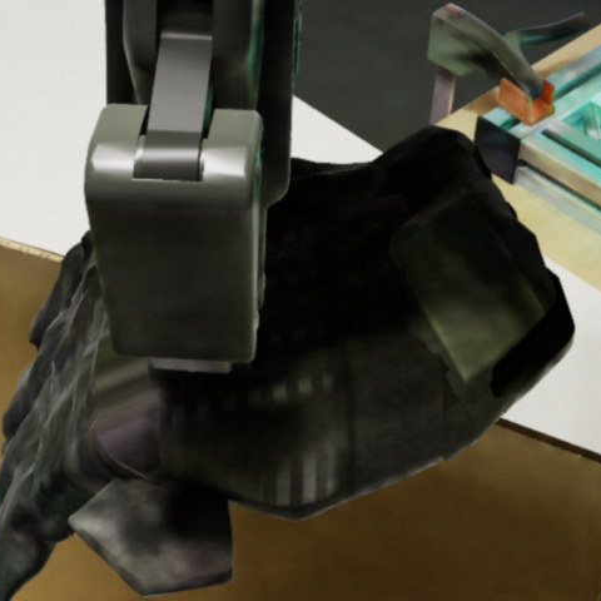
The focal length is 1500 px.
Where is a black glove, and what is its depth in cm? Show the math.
Pixel: (367, 304)
Opposite edges: (0, 463), (546, 266)
Span in pixels = √((546 − 0)² + (463 − 266)²) = 580 px
Real span ≈ 14.3 cm
Distance from the camera = focal length × real span / span in pixels = 1500 × 14.3 / 580 = 37.0 cm
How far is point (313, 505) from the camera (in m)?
0.32
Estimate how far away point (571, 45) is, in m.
1.22
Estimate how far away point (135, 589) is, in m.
0.30
